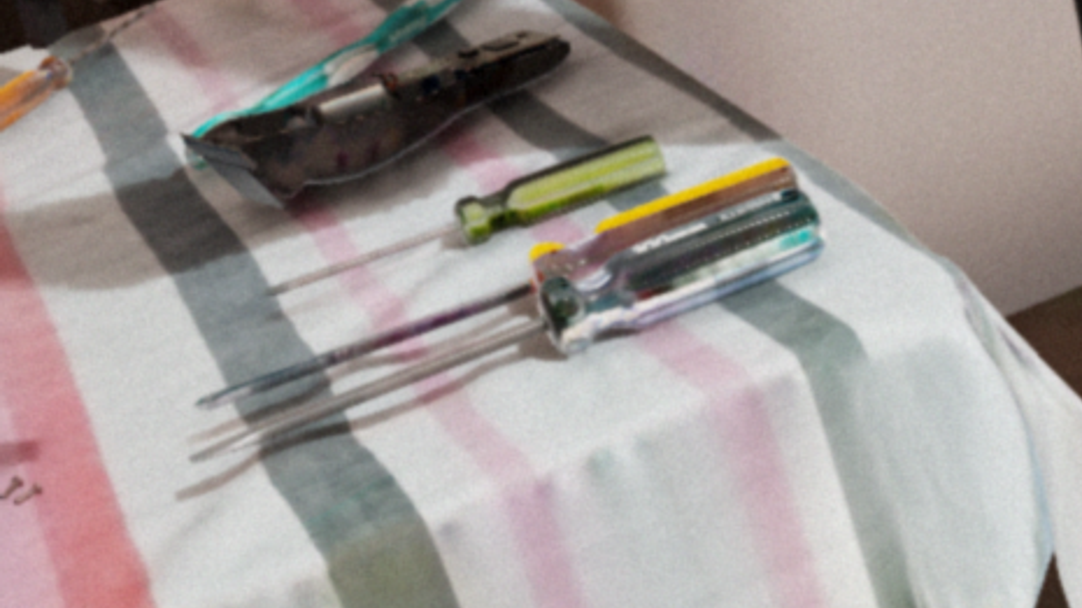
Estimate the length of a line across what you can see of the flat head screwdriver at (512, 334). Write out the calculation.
True size ≈ 18.3 cm
Edges: (190, 459), (821, 216)
Size in the image = √((821 − 190)² + (459 − 216)²) = 676 px
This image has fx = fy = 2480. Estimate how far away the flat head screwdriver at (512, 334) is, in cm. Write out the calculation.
Distance from the camera = focal length × true size ÷ size in the image = 2480 × 18.3 ÷ 676 = 67.1 cm
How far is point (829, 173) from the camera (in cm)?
76.2
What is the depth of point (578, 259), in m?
0.705
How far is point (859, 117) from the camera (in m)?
2.092
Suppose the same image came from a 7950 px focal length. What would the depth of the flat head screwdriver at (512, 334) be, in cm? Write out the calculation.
Distance from the camera = focal length × true size ÷ size in the image = 7950 × 18.3 ÷ 676 = 215.2 cm
